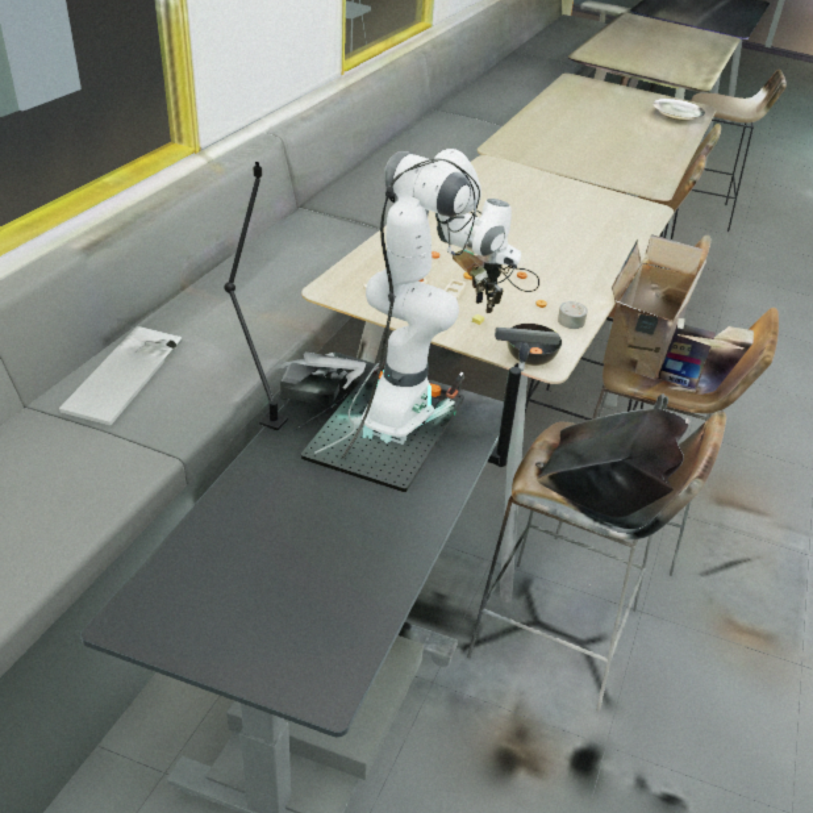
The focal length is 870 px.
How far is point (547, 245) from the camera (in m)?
3.261
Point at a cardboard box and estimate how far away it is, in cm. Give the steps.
Pixel: (638, 324)
Edges: (621, 368), (672, 240)
Apparent span = √((672 - 621)² + (368 - 240)²) = 138 px
Real span ≈ 51.3 cm
Distance from the camera = focal length × real span / apparent span = 870 × 51.3 / 138 = 323.4 cm
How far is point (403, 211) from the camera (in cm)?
202.7
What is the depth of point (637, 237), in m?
3.418
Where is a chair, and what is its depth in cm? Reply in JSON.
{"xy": [682, 483], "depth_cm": 246.3}
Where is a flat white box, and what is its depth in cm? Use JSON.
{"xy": [130, 355], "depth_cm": 276.5}
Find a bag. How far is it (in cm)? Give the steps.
Pixel: (638, 471)
Edges: (548, 488), (677, 443)
Apparent span = √((677 - 548)² + (488 - 443)²) = 137 px
Real span ≈ 39.8 cm
Distance from the camera = focal length × real span / apparent span = 870 × 39.8 / 137 = 252.7 cm
